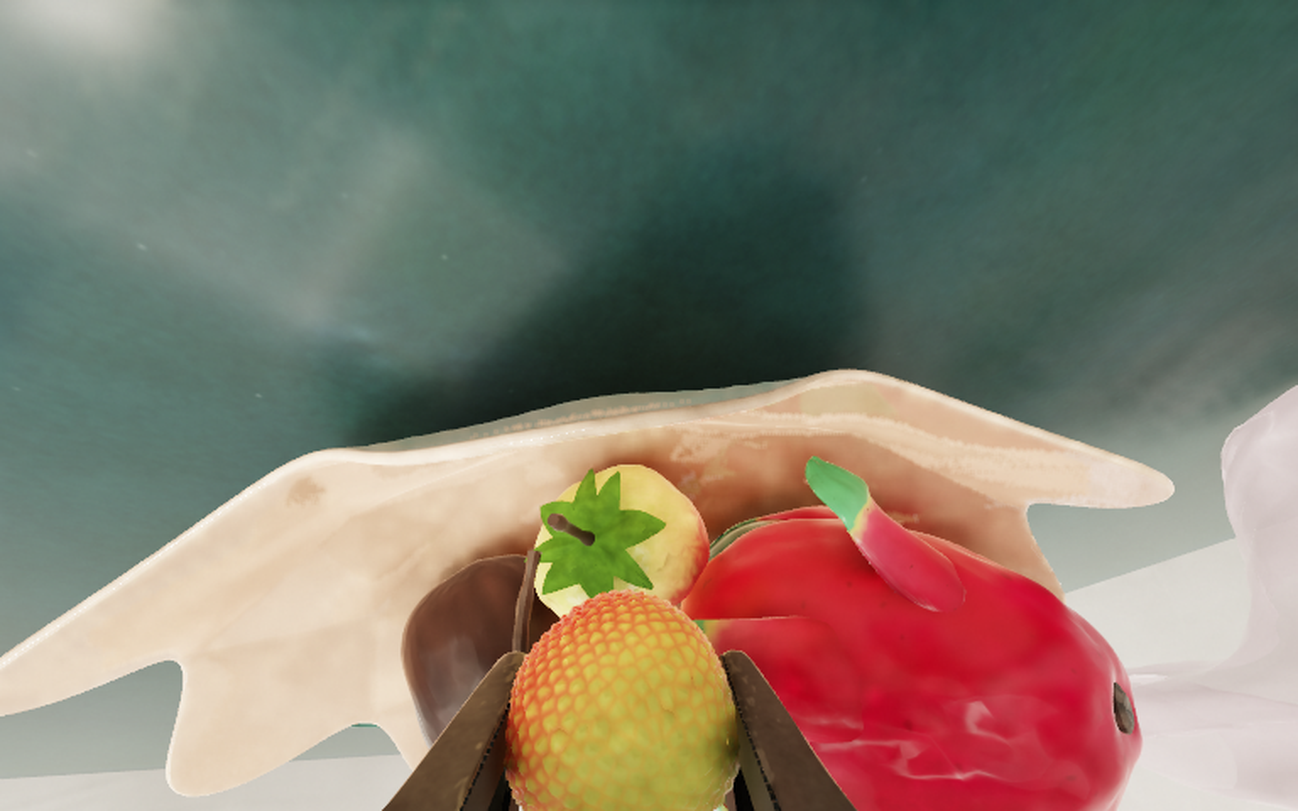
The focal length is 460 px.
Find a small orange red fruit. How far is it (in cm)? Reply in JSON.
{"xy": [648, 712], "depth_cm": 6.5}
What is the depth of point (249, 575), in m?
0.09
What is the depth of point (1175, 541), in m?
0.35
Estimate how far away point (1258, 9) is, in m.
0.09
